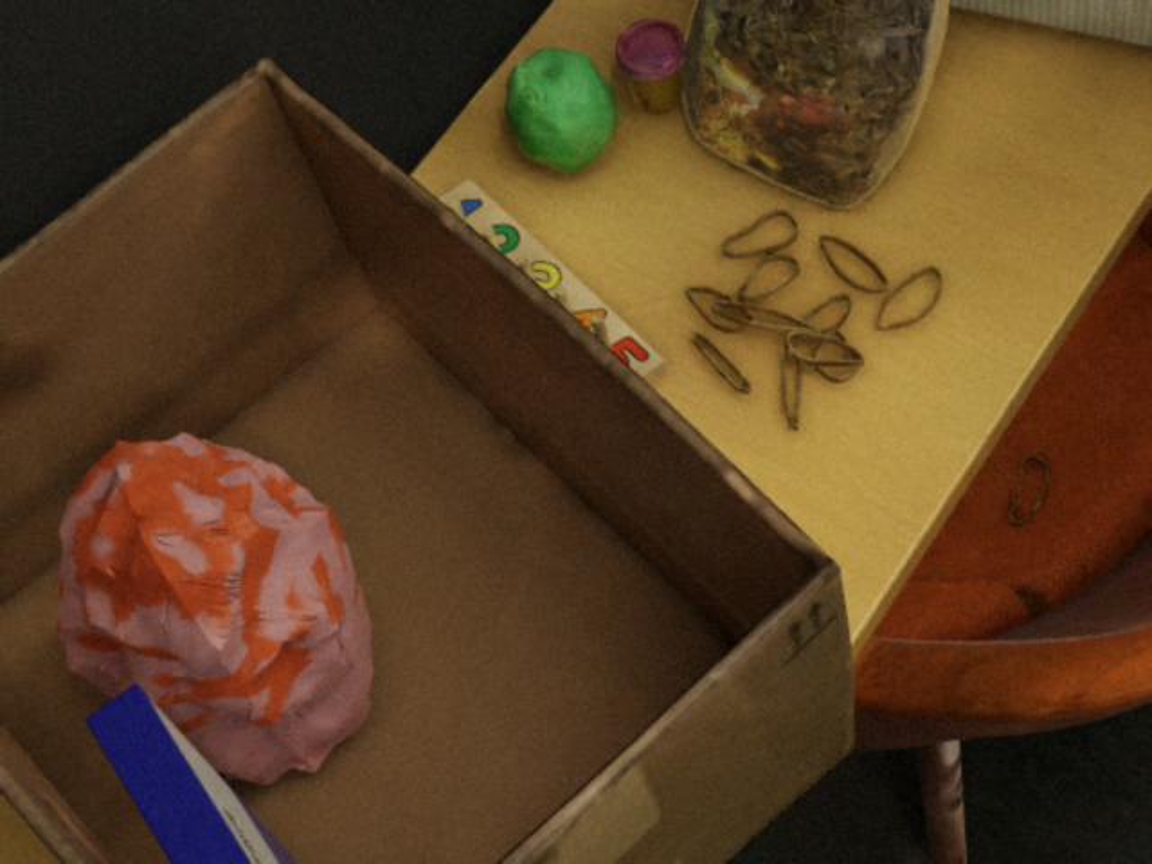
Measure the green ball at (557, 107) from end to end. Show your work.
Real size ≈ 8.4 cm
Edge pixels: (521, 61), (597, 158)
Size in the image = √((597 − 521)² + (158 − 61)²) = 123 px
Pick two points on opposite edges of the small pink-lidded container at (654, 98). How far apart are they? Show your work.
Real size ≈ 3.5 cm
Edge pixels: (633, 97), (681, 86)
Size in the image = √((681 − 633)² + (97 − 86)²) = 49 px
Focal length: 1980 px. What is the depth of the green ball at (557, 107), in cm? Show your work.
Depth = focal length × real size / size in the image = 1980 × 8.4 / 123 = 135.2 cm
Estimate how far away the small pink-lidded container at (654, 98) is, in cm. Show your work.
Depth = focal length × real size / size in the image = 1980 × 3.5 / 49 = 141.4 cm
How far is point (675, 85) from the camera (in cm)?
138.1
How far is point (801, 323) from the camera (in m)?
1.29
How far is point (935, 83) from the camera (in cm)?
138.2
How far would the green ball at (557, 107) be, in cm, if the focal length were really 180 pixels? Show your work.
Depth = focal length × real size / size in the image = 180 × 8.4 / 123 = 12.3 cm
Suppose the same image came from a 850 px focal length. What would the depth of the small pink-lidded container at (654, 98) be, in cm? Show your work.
Depth = focal length × real size / size in the image = 850 × 3.5 / 49 = 60.7 cm
